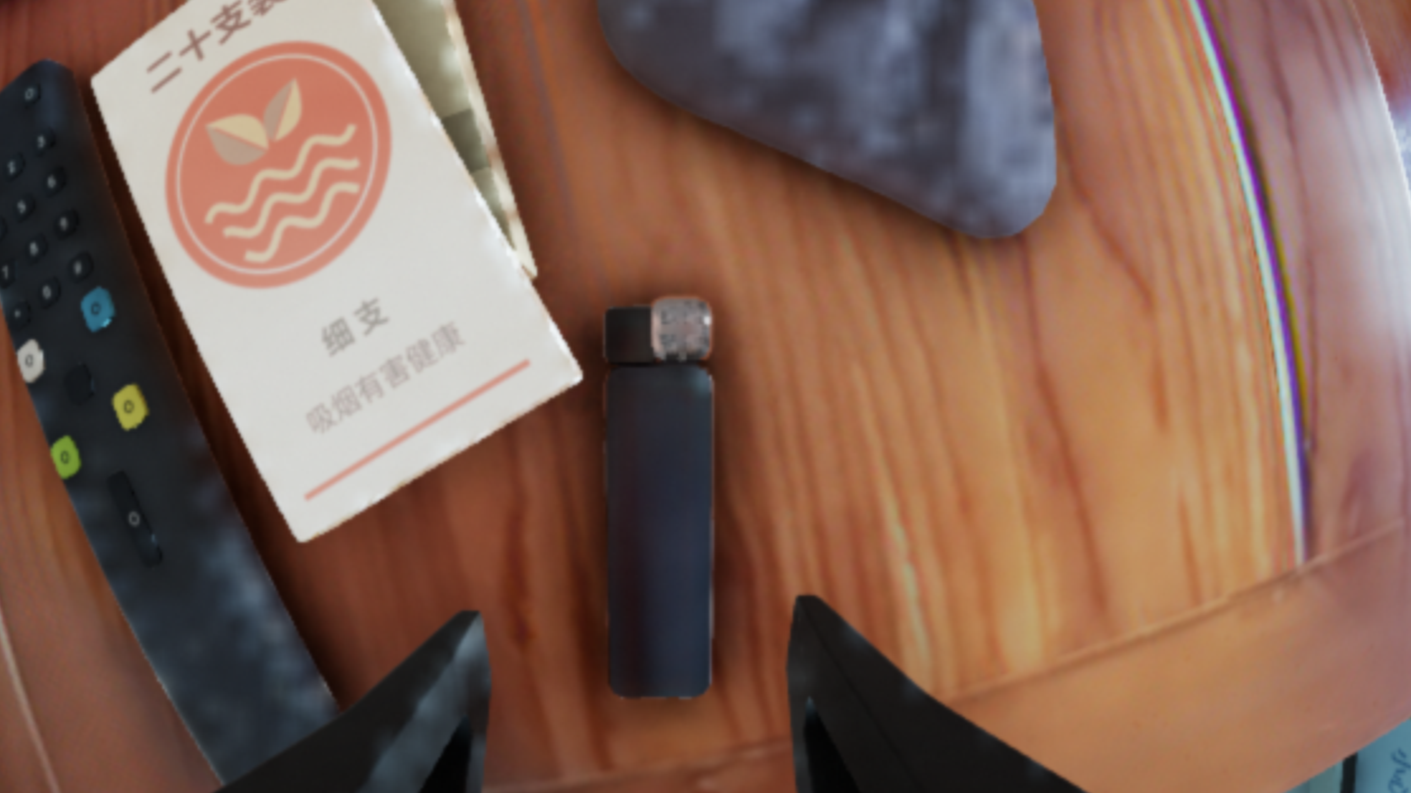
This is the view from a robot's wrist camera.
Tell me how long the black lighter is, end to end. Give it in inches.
3.1 inches.

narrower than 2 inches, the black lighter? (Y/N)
Y.

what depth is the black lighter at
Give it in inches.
6.1 inches.

